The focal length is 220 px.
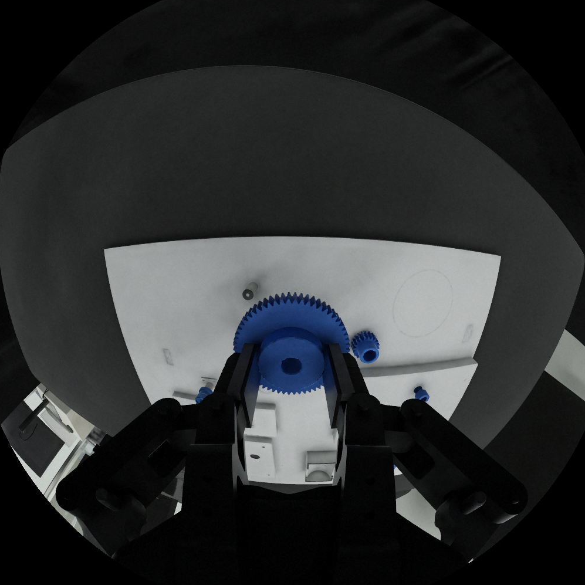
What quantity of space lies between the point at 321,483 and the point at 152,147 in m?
0.498

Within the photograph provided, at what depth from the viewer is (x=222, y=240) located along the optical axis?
0.153m

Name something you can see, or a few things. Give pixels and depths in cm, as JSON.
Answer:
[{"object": "small blue gear", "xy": [364, 345], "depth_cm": 16.0}, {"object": "large blue gear", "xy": [284, 349], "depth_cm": 10.0}]

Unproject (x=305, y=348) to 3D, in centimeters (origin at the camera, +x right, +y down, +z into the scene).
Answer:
(0.6, 2.6, 10.0)

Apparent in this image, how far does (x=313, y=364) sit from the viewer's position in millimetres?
103

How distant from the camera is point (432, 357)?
18.1cm

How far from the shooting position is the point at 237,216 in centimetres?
15.4

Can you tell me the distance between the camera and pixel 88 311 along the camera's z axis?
0.190 metres

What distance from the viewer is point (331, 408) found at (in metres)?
0.082

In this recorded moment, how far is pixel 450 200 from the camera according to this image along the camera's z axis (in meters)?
0.140

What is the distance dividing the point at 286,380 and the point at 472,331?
19.6cm

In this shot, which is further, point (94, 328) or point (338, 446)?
point (94, 328)

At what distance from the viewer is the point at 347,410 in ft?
0.208

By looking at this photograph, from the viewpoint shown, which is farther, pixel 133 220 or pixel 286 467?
pixel 286 467

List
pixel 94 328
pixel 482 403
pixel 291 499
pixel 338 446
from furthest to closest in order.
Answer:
pixel 482 403 > pixel 94 328 > pixel 338 446 > pixel 291 499

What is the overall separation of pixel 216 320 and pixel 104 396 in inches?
11.61

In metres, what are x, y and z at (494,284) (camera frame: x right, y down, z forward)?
(0.198, -0.008, 0.154)

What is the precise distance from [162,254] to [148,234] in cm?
2.7
